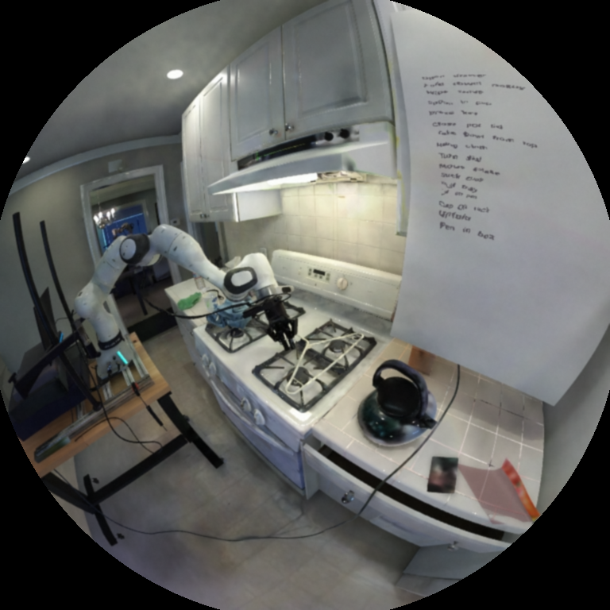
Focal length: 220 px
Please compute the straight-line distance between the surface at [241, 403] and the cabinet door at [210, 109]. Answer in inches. Estimated: 57.0 inches.
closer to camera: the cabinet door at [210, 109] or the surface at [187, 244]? Looks like the surface at [187, 244].
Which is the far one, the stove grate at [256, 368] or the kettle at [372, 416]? That's the stove grate.
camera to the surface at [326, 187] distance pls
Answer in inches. Estimated at 35.9 inches.
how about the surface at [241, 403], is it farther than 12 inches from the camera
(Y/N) Y.
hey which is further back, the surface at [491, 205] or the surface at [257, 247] The surface at [257, 247] is the more distant one.
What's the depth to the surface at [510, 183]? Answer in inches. I'd say 9.6 inches.
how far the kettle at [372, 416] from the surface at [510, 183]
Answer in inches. Approximately 24.5 inches.
